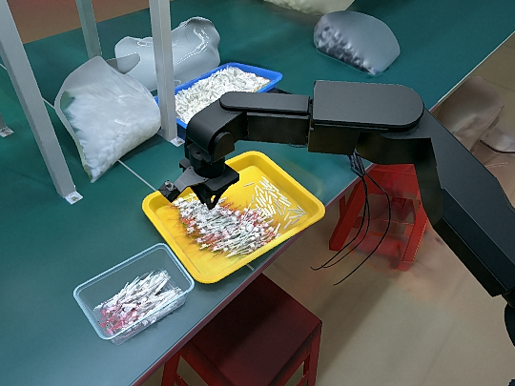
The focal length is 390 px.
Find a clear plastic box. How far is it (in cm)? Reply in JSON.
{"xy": [158, 254], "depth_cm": 73.6}
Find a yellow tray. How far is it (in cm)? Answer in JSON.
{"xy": [253, 166], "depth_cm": 98.6}
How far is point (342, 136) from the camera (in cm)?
61.8
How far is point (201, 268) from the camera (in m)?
0.77
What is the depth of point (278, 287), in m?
1.06
